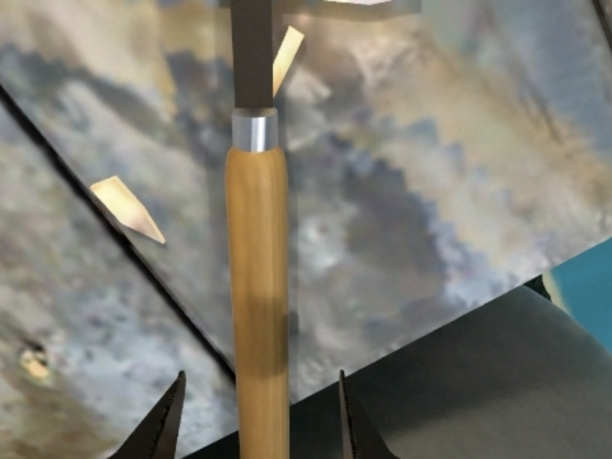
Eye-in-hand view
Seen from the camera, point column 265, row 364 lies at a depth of 134 mm.
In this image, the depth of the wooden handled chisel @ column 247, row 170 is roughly 114 mm.
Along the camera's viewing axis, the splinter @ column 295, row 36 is 112 mm out.
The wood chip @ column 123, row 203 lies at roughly 127 mm from the camera.
